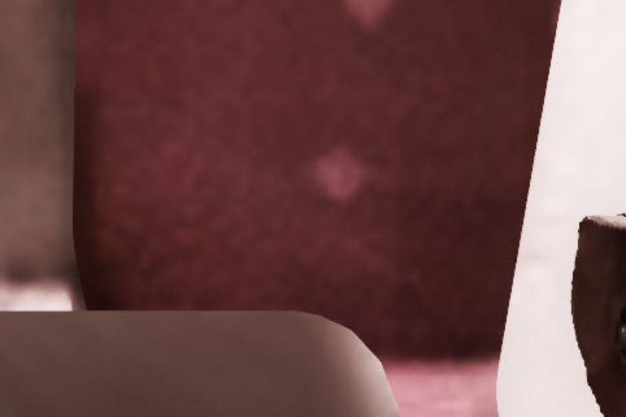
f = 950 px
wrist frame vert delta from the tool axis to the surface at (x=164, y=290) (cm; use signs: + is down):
0.7
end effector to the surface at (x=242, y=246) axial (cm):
0.8
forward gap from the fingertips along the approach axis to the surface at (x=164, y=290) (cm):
0.8
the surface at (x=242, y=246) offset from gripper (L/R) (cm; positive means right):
0.3
